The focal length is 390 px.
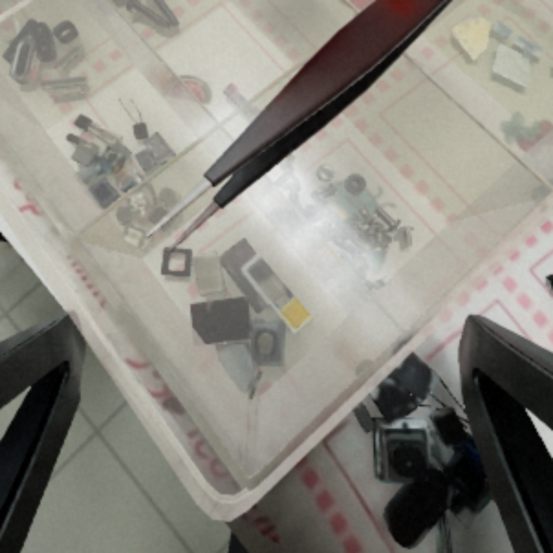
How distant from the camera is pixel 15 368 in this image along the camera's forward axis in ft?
0.254

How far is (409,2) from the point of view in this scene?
0.064m

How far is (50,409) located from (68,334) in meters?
0.016

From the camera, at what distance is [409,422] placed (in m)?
0.120

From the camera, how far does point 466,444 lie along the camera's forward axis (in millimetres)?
120

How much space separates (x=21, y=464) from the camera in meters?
0.086

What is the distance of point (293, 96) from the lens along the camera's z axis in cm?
6.0

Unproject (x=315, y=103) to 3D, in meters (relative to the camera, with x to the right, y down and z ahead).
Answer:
(0.006, -0.031, 0.060)

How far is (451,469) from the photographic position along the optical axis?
120 millimetres

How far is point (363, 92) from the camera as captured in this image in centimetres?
7.1

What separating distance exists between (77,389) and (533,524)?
98 mm

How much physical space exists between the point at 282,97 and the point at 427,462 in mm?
105

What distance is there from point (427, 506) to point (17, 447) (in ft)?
0.328

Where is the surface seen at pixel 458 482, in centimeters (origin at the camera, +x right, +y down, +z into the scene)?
(4.7, 4.8, 11.8)

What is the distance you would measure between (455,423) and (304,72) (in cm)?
10.4

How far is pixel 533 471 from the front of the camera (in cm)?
8.7

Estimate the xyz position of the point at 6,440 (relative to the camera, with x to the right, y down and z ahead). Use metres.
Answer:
(-0.057, 0.030, 0.088)

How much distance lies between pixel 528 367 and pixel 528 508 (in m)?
0.028
